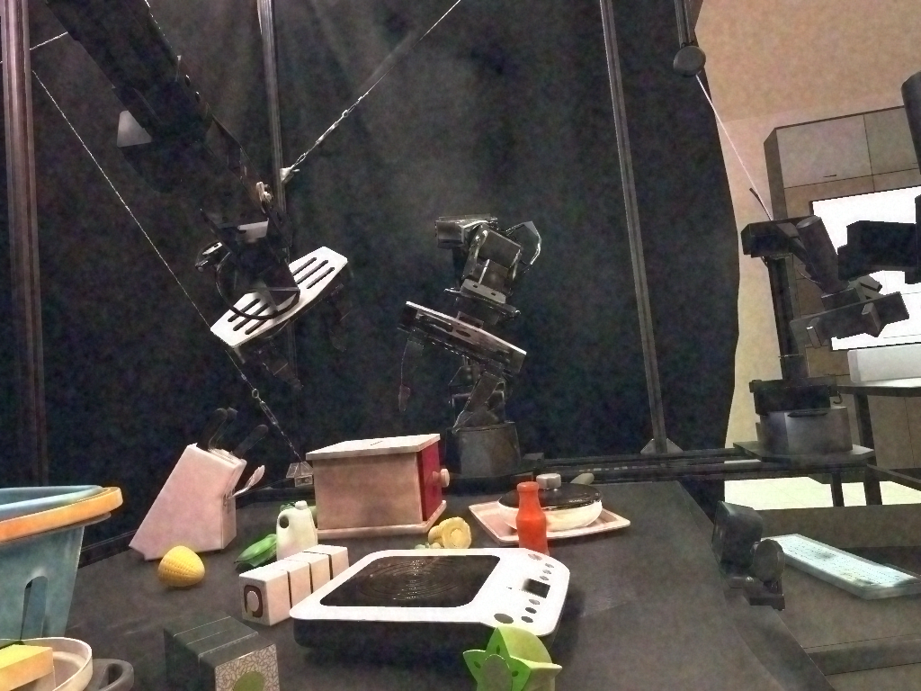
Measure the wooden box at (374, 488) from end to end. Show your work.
Real size ≈ 17.3 cm
Opposite edges: (314, 493), (448, 482)
Size in pixels = √((448 - 314)² + (493 - 482)²) = 134 px
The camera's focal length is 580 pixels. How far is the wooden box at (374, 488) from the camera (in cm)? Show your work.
Depth = focal length × real size / size in pixels = 580 × 17.3 / 134 = 74.9 cm
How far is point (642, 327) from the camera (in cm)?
108.4
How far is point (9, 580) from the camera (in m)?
0.346
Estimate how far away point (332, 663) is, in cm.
38.9
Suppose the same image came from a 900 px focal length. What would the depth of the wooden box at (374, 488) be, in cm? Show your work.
Depth = focal length × real size / size in pixels = 900 × 17.3 / 134 = 116.2 cm
